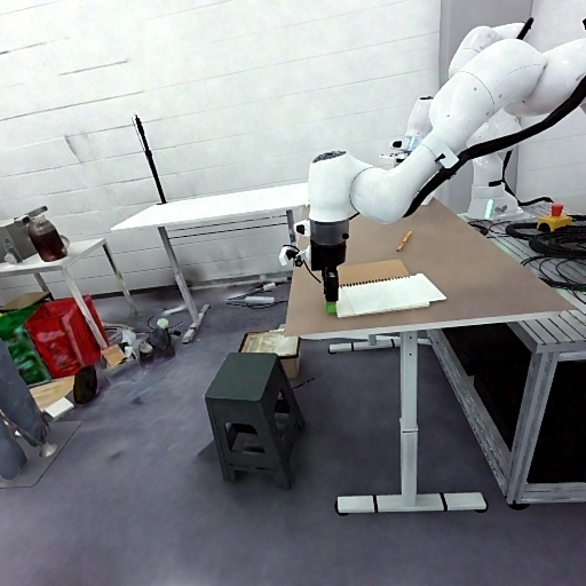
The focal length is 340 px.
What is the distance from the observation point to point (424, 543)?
1.14 metres

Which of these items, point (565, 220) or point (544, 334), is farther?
point (565, 220)

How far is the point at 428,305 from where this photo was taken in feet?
2.50

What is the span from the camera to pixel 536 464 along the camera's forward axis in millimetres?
1073

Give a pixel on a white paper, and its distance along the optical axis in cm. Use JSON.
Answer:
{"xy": [361, 301], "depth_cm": 81.5}

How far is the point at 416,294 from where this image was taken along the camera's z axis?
31.56 inches

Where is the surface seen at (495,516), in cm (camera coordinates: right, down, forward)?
(69.8, 77.3, 117.0)

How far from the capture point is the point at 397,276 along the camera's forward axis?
2.990 ft

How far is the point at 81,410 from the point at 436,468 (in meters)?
1.93

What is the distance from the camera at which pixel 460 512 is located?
1.20 m

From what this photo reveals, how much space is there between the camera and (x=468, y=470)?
1.32m

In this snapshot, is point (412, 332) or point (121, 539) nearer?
point (412, 332)

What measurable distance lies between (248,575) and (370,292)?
1048mm

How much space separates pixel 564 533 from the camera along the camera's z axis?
1.10 m

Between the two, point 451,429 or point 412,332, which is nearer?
point 412,332

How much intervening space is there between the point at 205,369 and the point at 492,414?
5.150ft

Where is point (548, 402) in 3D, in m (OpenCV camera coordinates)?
(0.954, 0.408, 1.263)

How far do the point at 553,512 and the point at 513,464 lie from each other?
11.85 inches

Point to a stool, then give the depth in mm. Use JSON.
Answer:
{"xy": [254, 378], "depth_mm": 1304}
